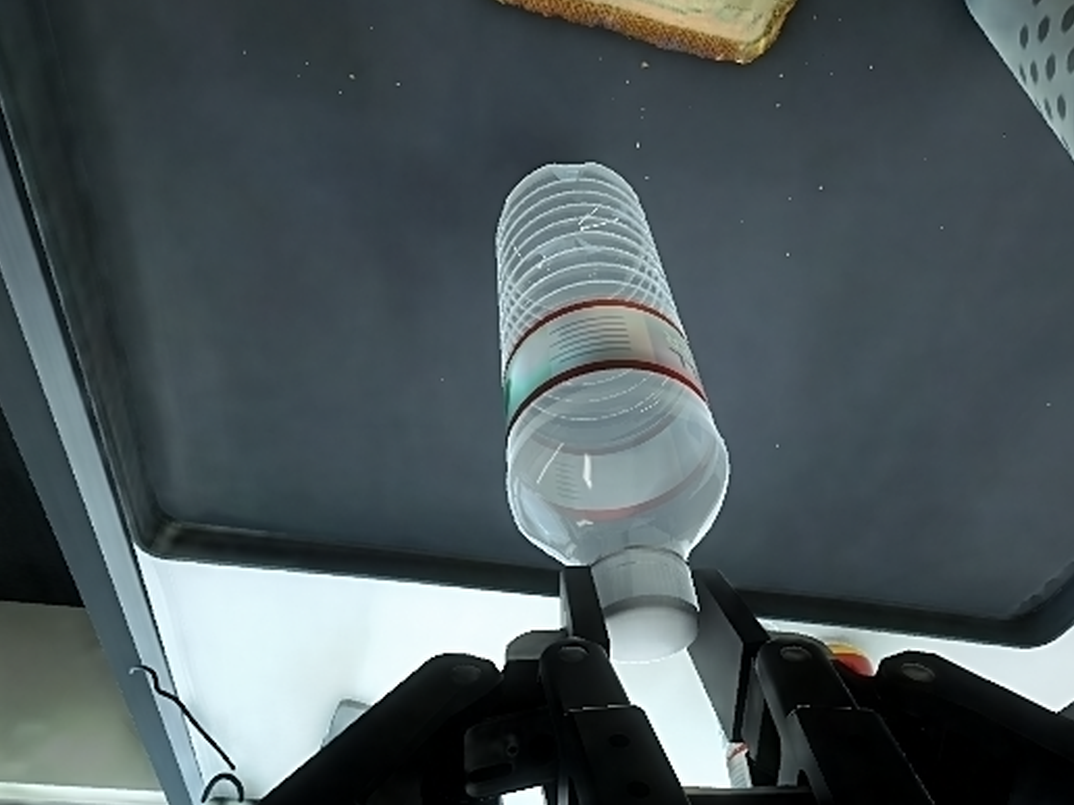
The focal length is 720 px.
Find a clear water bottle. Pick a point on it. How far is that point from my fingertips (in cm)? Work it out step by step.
Where the fingertips would meet: at (637, 604), depth ~ 16.9 cm
Clear water bottle: at (610, 350), depth ~ 18.6 cm
Forward = object depth - fingertip depth = 18.6 - 16.9 = 1.7 cm
Right of the fingertips ~ -0.4 cm
Down from the fingertips ~ -6.3 cm
Total distance = sqrt(forward**2 + right**2 + down**2) = sqrt(1.7**2 + (-0.4)**2 + (-6.3)**2) = 6.5 cm
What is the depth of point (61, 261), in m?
0.299
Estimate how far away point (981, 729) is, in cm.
10.6
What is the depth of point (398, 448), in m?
0.403
